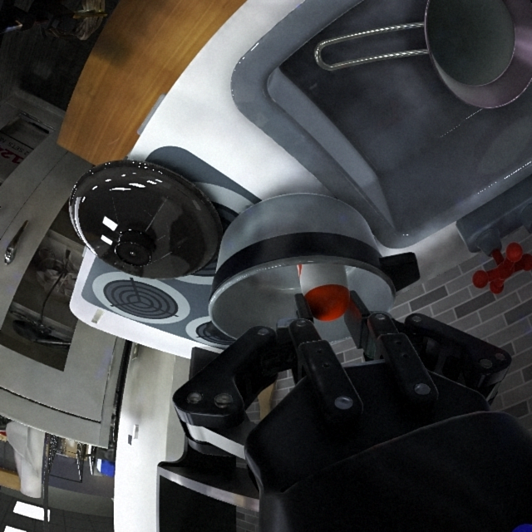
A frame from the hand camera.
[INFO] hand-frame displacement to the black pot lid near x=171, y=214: left: 10 cm, up: 6 cm, forward: 1 cm
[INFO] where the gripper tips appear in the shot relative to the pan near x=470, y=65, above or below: below
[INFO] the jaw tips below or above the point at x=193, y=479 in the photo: above
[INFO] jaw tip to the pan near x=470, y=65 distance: 23 cm
